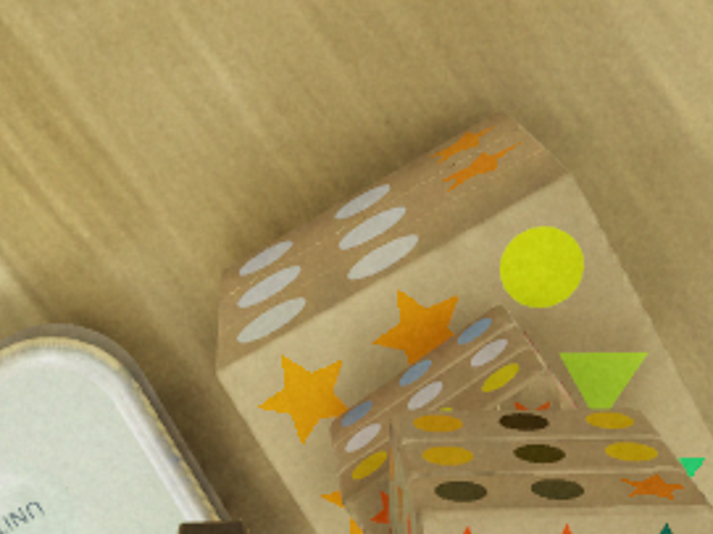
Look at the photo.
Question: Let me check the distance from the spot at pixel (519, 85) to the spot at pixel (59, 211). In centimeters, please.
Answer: It's about 8.1 cm.

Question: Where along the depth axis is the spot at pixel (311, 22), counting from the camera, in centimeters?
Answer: Looks like 25.3 cm.

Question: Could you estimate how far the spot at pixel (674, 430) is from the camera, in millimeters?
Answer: That's 216 mm.

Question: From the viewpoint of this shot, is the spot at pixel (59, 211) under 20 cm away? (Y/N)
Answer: N

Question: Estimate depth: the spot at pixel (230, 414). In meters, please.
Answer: Depth: 0.269 m.

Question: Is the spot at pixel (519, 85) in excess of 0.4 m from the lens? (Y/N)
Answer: N

